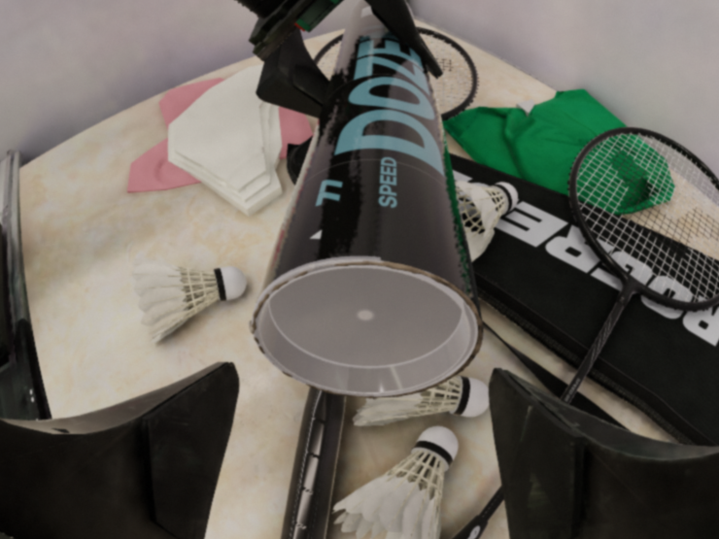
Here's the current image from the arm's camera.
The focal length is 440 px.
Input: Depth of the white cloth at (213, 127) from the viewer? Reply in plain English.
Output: I'd estimate 464mm.
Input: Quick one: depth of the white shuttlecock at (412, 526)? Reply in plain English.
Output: Its depth is about 195mm.
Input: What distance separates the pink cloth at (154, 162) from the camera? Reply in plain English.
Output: It's about 453mm away.
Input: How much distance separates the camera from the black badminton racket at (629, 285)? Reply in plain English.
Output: Around 294mm.
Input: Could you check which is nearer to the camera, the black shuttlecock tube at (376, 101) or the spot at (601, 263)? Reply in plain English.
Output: That's the black shuttlecock tube at (376, 101).
